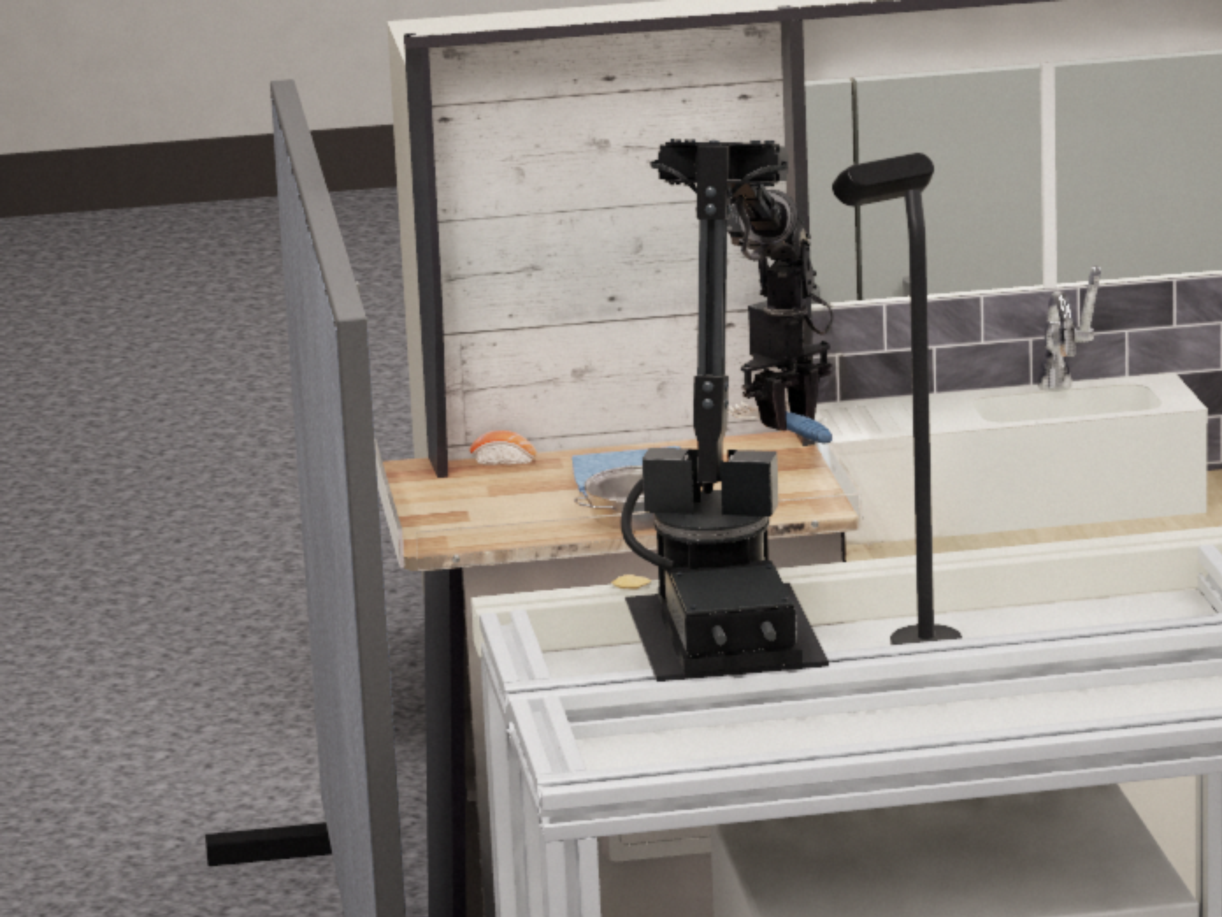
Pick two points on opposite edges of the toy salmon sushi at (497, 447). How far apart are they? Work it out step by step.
Physical span ≈ 5.8 cm
Edges: (470, 447), (533, 447)
Span in pixels = 533 − 470 = 63 px
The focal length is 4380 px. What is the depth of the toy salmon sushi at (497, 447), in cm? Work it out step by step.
Distance from the camera = focal length × physical span ÷ span in pixels = 4380 × 5.8 ÷ 63 = 403.2 cm
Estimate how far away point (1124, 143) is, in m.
4.637
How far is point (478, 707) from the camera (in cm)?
387.4
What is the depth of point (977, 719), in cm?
350.4
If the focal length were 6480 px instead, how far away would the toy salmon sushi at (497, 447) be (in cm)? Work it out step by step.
Distance from the camera = focal length × physical span ÷ span in pixels = 6480 × 5.8 ÷ 63 = 596.6 cm
